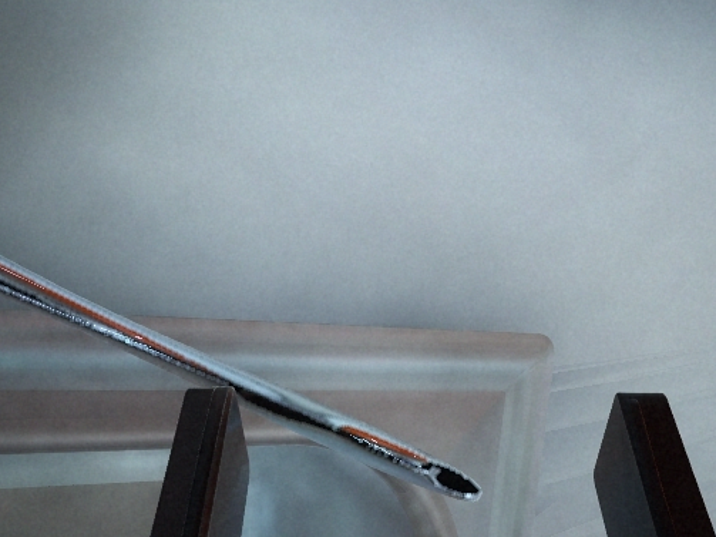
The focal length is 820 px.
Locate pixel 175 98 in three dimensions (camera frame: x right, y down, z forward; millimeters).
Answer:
(-43, -40, 194)

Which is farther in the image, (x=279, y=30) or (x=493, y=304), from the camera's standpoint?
(x=493, y=304)

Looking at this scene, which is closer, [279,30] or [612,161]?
[279,30]

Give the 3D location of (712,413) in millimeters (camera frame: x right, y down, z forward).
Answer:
(126, 52, 287)

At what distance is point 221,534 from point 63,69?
118 mm

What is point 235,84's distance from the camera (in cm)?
19.9

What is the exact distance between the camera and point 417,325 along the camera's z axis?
229 millimetres

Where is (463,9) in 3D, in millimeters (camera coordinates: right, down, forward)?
(29, -72, 225)

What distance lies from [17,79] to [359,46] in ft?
0.270

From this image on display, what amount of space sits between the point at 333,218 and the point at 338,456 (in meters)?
0.101

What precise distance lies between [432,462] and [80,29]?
131 millimetres

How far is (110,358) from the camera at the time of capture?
19.0 centimetres

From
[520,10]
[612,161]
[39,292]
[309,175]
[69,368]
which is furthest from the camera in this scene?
[612,161]

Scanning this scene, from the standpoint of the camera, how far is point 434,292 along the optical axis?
230 millimetres

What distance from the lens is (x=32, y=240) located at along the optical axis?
0.601 feet

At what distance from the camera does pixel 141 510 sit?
31.5 centimetres

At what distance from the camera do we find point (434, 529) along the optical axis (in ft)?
0.779

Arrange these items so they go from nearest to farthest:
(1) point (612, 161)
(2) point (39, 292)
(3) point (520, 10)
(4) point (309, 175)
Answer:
(2) point (39, 292) < (4) point (309, 175) < (3) point (520, 10) < (1) point (612, 161)

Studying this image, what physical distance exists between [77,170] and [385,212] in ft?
0.257

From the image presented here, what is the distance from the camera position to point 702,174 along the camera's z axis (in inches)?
10.74

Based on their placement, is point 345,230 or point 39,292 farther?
point 345,230

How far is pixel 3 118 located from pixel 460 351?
0.131 meters

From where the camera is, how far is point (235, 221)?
0.203 meters
